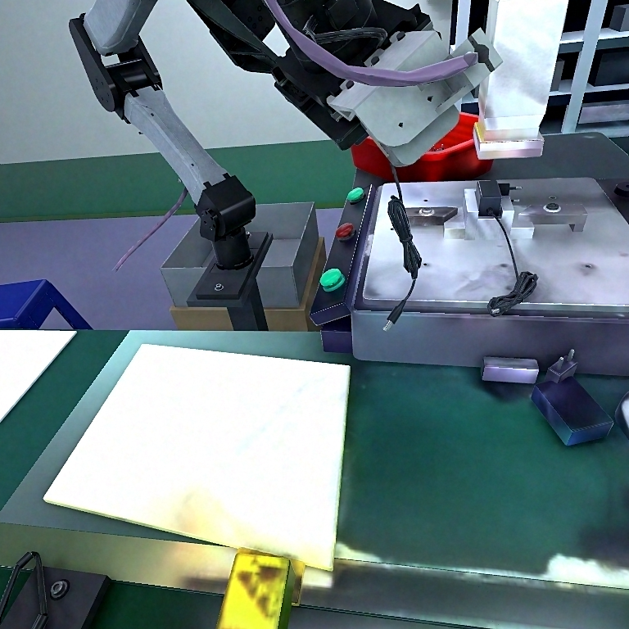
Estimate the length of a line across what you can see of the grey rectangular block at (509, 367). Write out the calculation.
True span ~ 2.9 cm
Edges: (508, 382), (510, 358)
Span in pixels = sqrt((510 - 508)**2 + (382 - 358)**2) = 24 px
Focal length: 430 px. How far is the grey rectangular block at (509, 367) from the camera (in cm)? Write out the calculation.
Distance from the camera = focal length * true span / span in pixels = 430 * 2.9 / 24 = 52.0 cm
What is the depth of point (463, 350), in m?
0.516
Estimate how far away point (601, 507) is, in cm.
38.7
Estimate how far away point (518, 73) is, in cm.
45.6
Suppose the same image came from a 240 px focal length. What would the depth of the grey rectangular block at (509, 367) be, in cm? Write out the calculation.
Distance from the camera = focal length * true span / span in pixels = 240 * 2.9 / 24 = 29.0 cm
